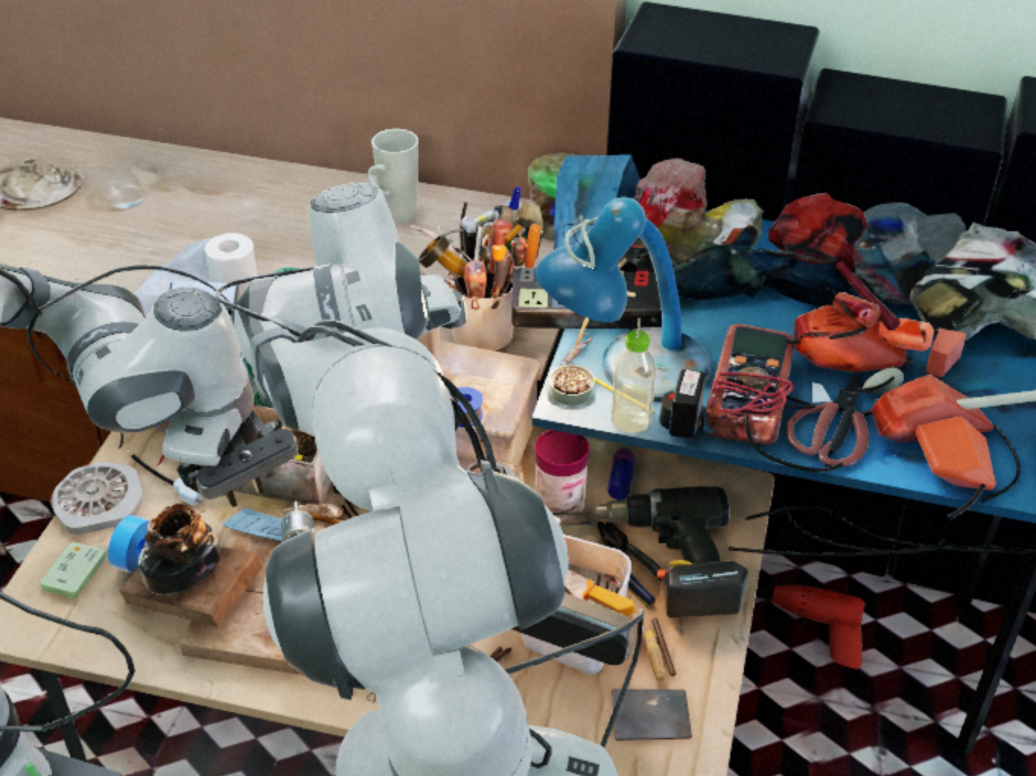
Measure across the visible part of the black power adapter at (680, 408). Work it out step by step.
Physical size ≈ 8.9 cm
Endpoints: (678, 436), (685, 369)
Apparent size = sqrt((685 - 678)^2 + (436 - 369)^2) = 67 px
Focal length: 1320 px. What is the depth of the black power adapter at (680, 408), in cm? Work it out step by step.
Distance = focal length * physical size / apparent size = 1320 * 8.9 / 67 = 175.3 cm
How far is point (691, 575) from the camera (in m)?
1.74
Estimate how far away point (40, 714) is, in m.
2.33
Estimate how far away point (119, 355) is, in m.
1.41
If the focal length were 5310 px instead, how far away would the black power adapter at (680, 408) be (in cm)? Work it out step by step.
Distance = focal length * physical size / apparent size = 5310 * 8.9 / 67 = 705.4 cm
